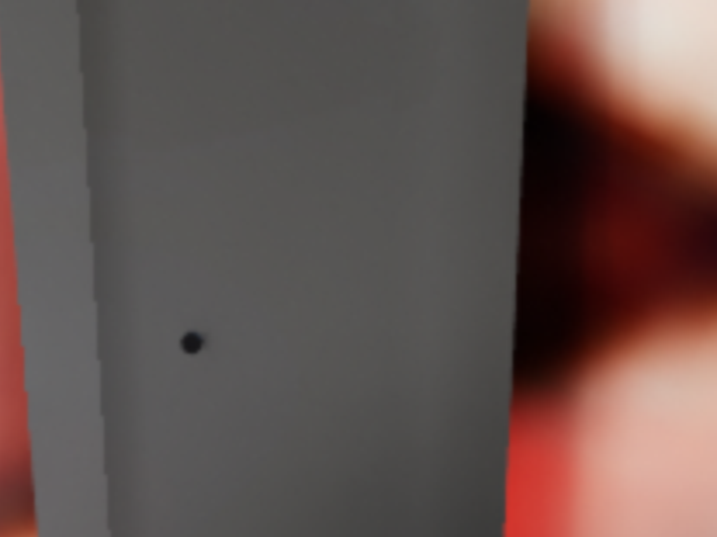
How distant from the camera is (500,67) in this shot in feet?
0.248

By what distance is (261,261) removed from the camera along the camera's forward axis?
0.255ft

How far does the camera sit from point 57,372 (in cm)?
7.8

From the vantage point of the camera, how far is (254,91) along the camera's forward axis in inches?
2.97

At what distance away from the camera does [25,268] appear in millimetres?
76

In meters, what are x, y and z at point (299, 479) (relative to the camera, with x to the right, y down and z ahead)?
(-0.004, 0.014, 0.081)

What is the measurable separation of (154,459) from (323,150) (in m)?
0.024

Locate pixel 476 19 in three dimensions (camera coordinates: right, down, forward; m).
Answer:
(0.007, -0.015, 0.075)

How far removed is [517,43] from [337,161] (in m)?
0.013

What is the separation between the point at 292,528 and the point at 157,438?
0.45 inches

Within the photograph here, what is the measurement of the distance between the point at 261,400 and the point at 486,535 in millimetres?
18

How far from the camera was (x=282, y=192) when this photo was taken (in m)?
0.077

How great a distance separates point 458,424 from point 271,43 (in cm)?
2.8

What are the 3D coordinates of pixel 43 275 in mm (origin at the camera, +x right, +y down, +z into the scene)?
(-20, 0, 77)

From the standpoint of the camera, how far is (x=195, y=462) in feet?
0.264

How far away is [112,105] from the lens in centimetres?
7.5

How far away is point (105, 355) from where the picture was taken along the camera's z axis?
7.8 cm

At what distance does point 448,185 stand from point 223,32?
1.7 centimetres
